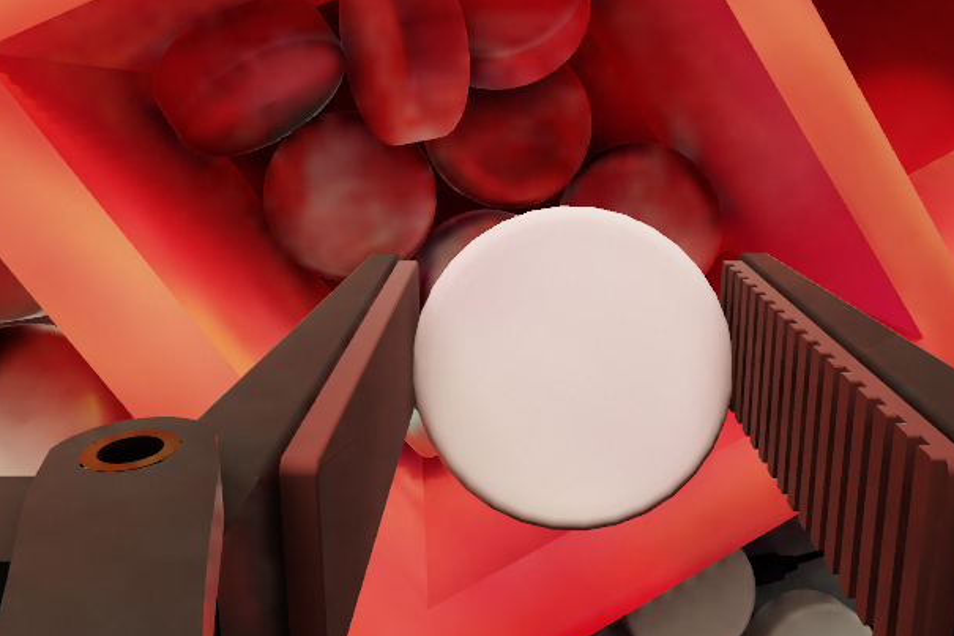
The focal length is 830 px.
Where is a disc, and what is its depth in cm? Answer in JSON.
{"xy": [284, 73], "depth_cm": 21.4}
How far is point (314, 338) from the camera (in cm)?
9.1
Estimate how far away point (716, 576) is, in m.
0.292
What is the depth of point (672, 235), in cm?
24.6
